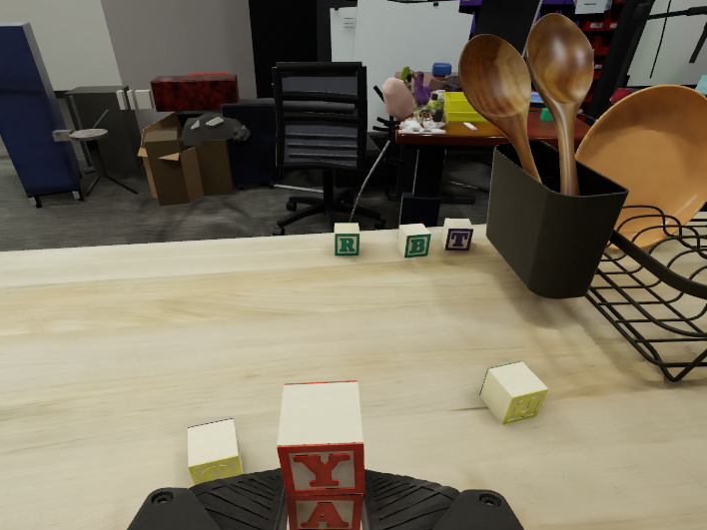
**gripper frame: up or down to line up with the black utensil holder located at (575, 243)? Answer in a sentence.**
For pointing at the black utensil holder located at (575, 243), the required vertical shift in the end effector's frame is up.

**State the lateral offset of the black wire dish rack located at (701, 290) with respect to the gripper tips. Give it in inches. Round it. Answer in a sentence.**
The left-right offset of the black wire dish rack located at (701, 290) with respect to the end effector is 10 inches to the right.

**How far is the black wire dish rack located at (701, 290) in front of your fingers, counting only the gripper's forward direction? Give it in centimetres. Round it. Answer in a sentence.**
In the gripper's forward direction, the gap from the tips to the black wire dish rack located at (701, 290) measures 11 centimetres.

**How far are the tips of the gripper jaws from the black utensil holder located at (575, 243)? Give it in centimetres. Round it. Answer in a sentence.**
Measured from the fingertips, the black utensil holder located at (575, 243) is 28 centimetres away.

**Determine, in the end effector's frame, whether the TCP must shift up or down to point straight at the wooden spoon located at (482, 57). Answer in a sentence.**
In the gripper frame, pointing straight at the wooden spoon located at (482, 57) requires the gripper to move up.

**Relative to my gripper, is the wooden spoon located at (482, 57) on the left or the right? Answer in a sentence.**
Relative to my fingers, the wooden spoon located at (482, 57) is on my right.

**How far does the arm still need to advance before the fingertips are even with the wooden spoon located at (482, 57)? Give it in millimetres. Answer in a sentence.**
For the fingertips to be even with the wooden spoon located at (482, 57), the arm must advance 259 millimetres.

